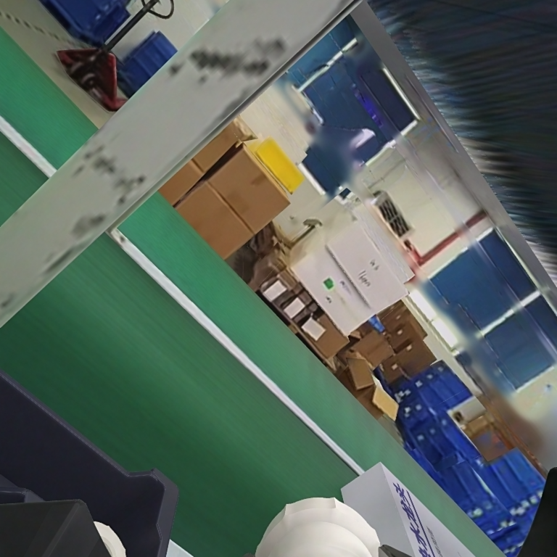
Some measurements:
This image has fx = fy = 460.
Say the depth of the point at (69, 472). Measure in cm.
roughly 32.1 cm
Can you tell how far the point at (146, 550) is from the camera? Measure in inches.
roughly 11.6 in
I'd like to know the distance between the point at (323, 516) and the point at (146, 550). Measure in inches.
roughly 7.9 in
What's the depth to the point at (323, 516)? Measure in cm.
roughly 15.2 cm
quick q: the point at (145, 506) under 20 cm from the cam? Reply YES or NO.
NO
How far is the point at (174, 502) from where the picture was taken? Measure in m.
roughly 0.325 m
